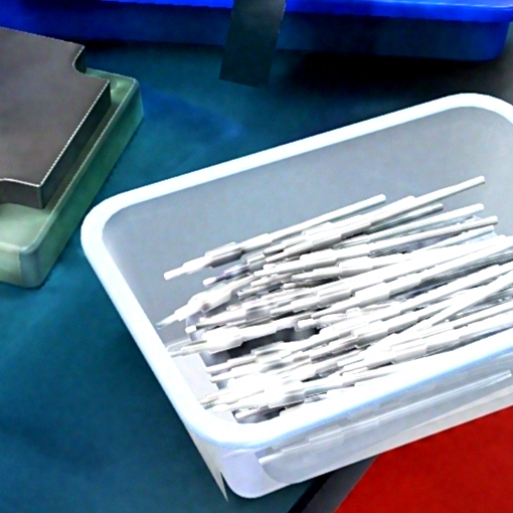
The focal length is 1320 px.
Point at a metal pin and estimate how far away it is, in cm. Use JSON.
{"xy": [331, 254], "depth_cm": 51.3}
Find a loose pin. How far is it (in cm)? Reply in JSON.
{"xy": [337, 328], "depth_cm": 49.5}
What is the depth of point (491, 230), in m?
0.56
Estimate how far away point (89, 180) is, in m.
0.58
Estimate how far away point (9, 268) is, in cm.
54.7
